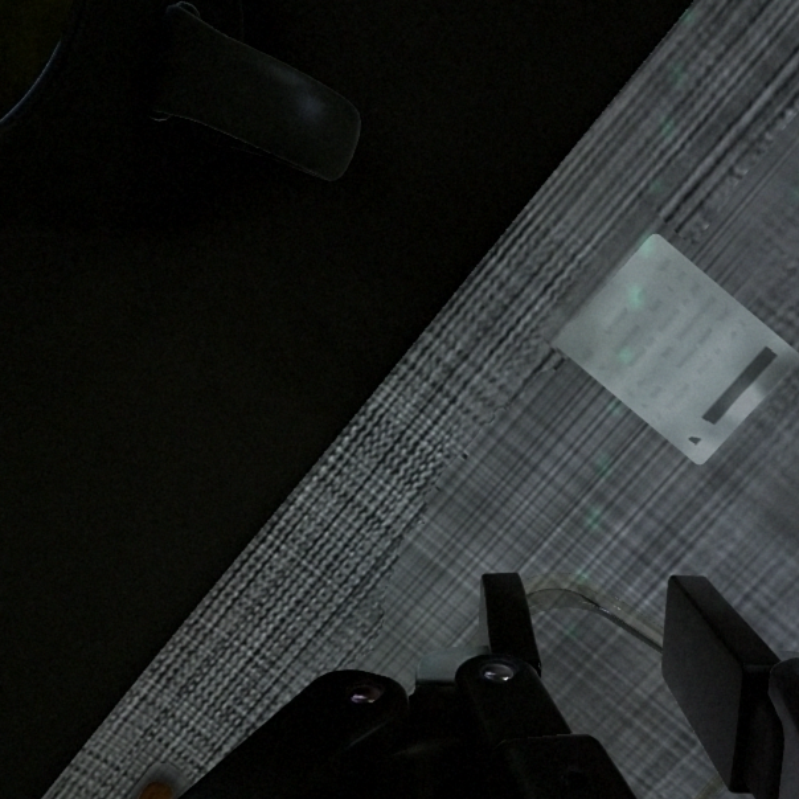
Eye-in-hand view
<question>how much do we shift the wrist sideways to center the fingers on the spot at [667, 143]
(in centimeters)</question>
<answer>Roughly 3.9 cm to the right.</answer>
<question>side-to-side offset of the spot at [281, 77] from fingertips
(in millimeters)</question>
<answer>Best guess: 60 mm to the left.</answer>
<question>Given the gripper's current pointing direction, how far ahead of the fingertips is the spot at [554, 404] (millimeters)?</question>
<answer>Estimated 105 mm.</answer>
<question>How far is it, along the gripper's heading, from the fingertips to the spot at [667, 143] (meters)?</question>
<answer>Close to 0.102 m.</answer>
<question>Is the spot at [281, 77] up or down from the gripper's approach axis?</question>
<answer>Move the gripper up.</answer>
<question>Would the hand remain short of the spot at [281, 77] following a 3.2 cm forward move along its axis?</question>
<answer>nope</answer>
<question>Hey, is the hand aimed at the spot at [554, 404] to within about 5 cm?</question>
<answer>yep</answer>
